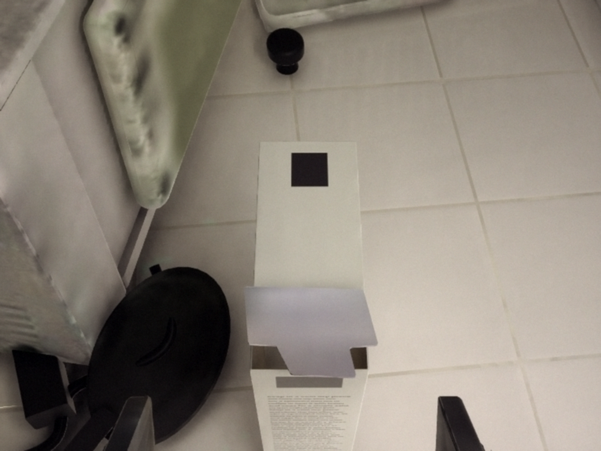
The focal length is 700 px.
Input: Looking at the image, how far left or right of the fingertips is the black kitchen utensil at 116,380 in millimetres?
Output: left by 98 mm
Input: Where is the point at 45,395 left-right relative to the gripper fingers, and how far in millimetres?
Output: left by 131 mm
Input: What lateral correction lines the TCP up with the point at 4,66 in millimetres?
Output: left by 105 mm
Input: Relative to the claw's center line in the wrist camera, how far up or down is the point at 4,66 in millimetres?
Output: up by 95 mm
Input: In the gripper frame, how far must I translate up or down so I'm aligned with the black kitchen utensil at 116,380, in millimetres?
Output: down by 76 mm
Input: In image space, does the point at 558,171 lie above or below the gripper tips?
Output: above
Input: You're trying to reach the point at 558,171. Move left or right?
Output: right
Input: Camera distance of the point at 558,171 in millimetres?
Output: 474 mm
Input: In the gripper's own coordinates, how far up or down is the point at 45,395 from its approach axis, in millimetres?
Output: down by 76 mm
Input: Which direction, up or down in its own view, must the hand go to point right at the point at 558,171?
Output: up
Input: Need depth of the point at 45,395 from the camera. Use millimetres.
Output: 364 mm
